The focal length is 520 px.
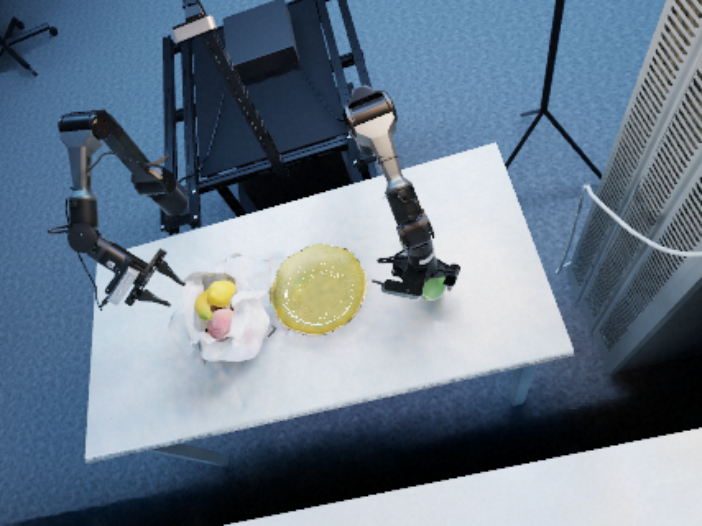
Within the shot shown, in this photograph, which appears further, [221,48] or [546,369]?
[546,369]

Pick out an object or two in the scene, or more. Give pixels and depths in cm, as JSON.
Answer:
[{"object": "amber glass plate", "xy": [323, 293], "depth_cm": 131.2}, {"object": "pink peach", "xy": [217, 331], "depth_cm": 116.0}, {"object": "white cloth bag", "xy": [249, 337], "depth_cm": 121.1}]

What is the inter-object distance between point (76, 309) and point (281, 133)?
1490mm

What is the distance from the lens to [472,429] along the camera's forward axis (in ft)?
5.929

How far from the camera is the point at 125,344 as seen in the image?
1381 millimetres

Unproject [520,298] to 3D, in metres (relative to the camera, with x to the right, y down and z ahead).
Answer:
(0.386, 0.081, 1.202)

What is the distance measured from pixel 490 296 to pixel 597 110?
1451 millimetres

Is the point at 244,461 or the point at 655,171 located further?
the point at 244,461

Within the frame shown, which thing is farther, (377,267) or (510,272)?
(377,267)

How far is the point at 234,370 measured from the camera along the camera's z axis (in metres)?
1.278

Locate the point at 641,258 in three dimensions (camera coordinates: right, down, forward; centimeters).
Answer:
(69.8, -1.0, 127.7)

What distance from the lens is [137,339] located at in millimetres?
1380

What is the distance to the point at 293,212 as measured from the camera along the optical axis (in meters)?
1.446

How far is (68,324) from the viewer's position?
2.381 meters

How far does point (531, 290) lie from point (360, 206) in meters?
0.486

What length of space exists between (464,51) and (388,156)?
1.814 m

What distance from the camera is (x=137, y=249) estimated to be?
1515mm

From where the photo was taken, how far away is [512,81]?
7.927 feet
